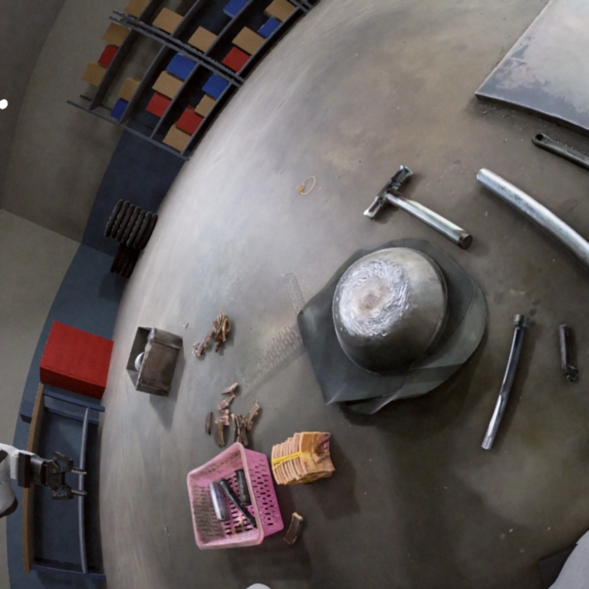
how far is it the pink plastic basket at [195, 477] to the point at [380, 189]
792 mm
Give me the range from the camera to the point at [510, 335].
285 mm
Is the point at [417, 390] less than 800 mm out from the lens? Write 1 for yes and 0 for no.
1
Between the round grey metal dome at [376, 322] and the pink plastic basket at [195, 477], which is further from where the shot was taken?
The pink plastic basket
